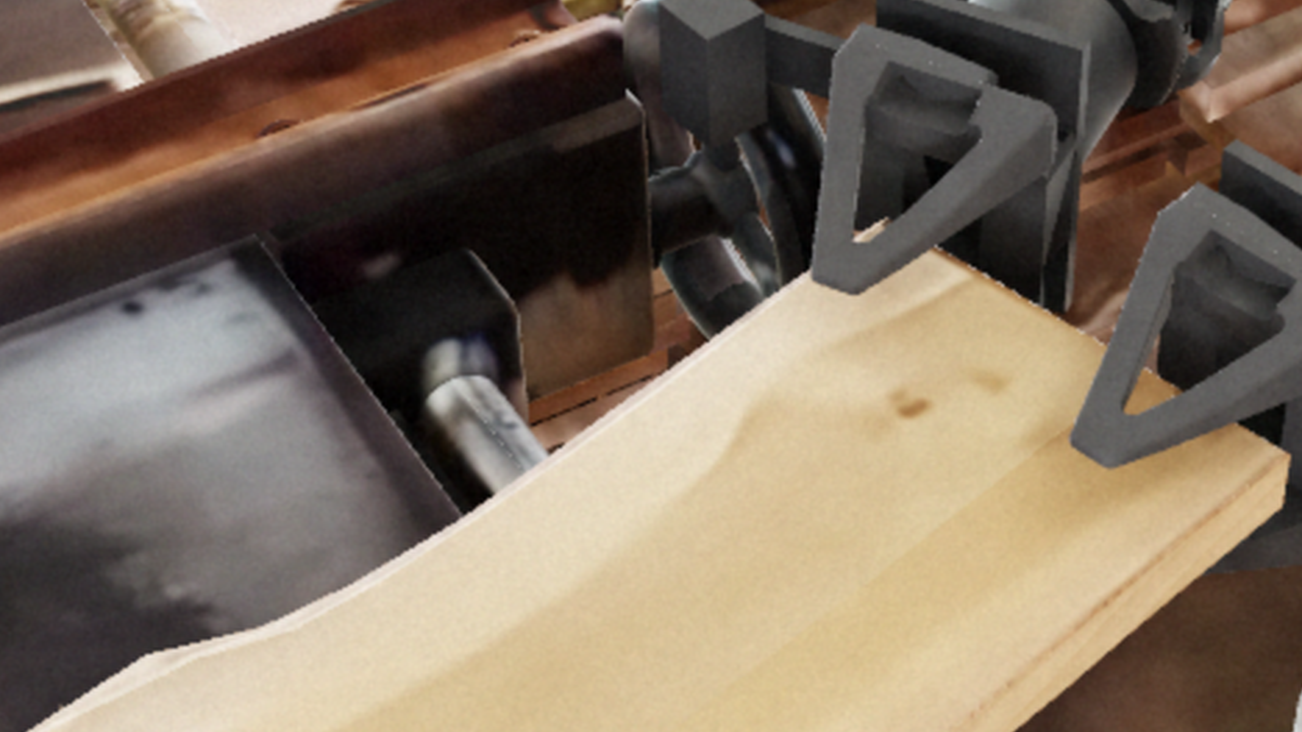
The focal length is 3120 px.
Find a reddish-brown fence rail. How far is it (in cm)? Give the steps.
Pixel: (59, 224)
Endpoints: (57, 114), (119, 283)
Apparent size = √((119 - 57)² + (283 - 114)²) = 180 px
Physical size ≈ 5.5 cm
Distance = focal length · physical size / apparent size = 3120 · 5.5 / 180 = 95.3 cm
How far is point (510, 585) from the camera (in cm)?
78.7
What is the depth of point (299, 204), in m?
0.94
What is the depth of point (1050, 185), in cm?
89.6
